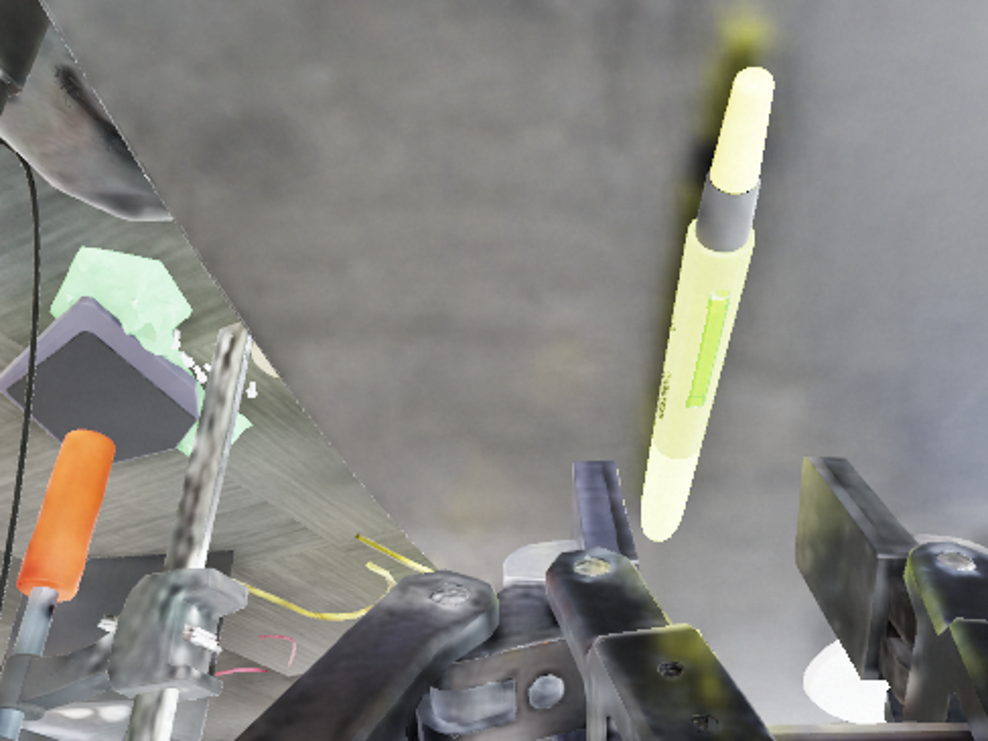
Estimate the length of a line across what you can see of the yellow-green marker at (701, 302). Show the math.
Actual size ~ 1.2 cm
Opposite edges: (675, 297), (736, 309)
Apparent size = sqrt((736 - 675)**2 + (309 - 297)**2) = 62 px
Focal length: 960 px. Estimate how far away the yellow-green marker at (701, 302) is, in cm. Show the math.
Distance from the camera = focal length * actual size / apparent size = 960 * 1.2 / 62 = 18.6 cm
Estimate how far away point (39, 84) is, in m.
0.858
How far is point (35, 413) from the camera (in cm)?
145.5
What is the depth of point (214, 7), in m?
0.148
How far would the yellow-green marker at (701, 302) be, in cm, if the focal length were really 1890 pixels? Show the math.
Distance from the camera = focal length * actual size / apparent size = 1890 * 1.2 / 62 = 36.6 cm
